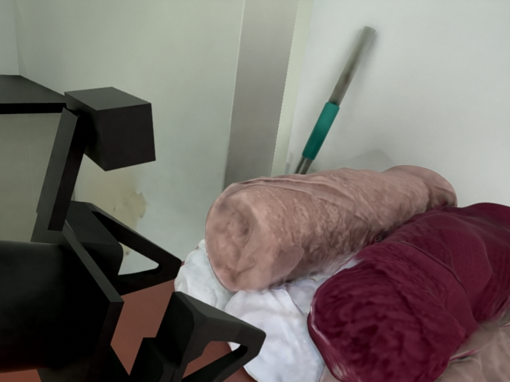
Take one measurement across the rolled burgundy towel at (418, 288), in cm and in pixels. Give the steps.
True size ≈ 14.3 cm
Opposite edges: (378, 234), (469, 354)
Apparent size = sqrt((469 - 378)^2 + (354 - 234)^2) = 151 px
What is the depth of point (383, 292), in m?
0.294
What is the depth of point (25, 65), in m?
1.603
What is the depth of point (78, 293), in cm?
17.3
